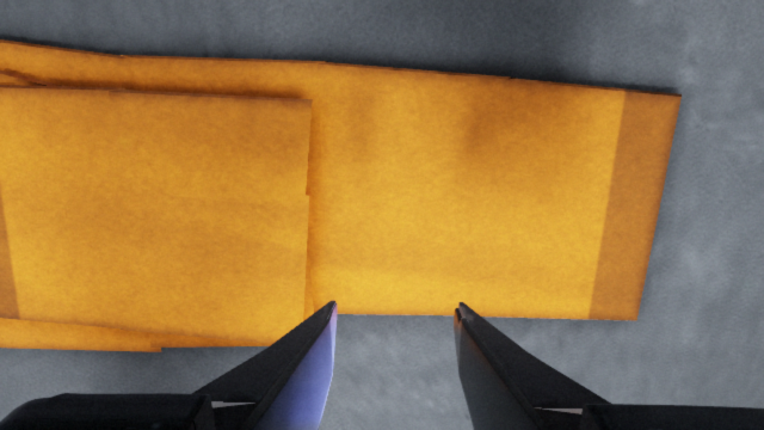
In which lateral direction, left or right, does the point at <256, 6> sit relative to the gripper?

left

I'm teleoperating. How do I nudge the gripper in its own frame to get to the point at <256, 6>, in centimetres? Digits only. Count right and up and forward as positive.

-6.0, 10.1, 7.6

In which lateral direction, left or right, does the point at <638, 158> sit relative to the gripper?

right

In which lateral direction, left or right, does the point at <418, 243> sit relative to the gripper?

right

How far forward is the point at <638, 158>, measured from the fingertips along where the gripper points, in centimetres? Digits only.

6.7

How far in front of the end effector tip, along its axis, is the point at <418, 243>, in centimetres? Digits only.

6.4

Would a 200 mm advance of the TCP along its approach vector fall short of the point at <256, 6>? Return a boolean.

False

